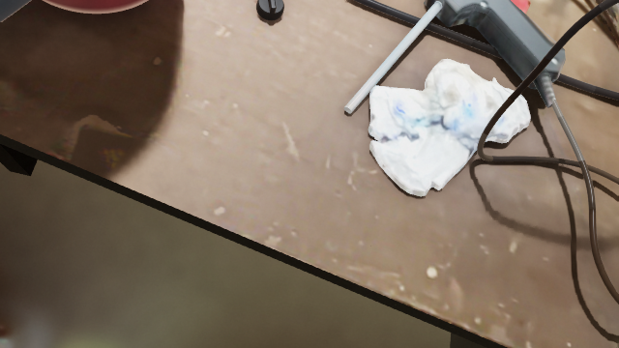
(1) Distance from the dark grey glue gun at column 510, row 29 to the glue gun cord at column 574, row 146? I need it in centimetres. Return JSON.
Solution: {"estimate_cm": 9.9}
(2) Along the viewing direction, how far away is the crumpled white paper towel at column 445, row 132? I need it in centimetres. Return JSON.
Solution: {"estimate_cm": 34.9}
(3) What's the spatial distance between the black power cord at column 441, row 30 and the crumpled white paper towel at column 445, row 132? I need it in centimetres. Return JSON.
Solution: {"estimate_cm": 8.9}
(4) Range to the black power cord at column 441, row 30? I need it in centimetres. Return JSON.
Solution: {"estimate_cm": 38.2}
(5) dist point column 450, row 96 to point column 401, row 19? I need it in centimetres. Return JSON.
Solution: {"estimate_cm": 7.6}
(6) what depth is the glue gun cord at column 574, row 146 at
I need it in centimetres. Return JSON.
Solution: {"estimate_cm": 34.7}
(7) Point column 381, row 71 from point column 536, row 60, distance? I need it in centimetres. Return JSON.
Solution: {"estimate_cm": 11.6}
